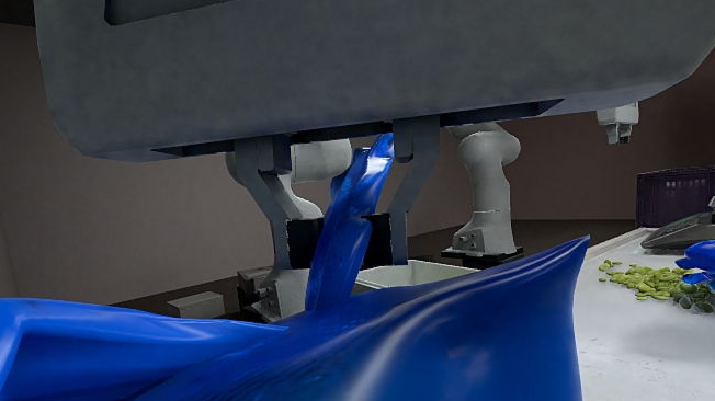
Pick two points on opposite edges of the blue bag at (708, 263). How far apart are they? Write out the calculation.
Physical span ≈ 5.5 cm
Opposite edges: (704, 241), (711, 280)
Span in the image = √((711 − 704)² + (280 − 241)²) = 40 px
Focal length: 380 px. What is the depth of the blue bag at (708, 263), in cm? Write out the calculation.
Depth = focal length × physical span / span in the image = 380 × 5.5 / 40 = 52.2 cm
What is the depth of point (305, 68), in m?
0.112
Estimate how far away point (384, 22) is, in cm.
10.6
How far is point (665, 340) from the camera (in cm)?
56.5
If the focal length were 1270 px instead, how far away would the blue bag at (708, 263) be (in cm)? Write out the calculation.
Depth = focal length × physical span / span in the image = 1270 × 5.5 / 40 = 174.6 cm
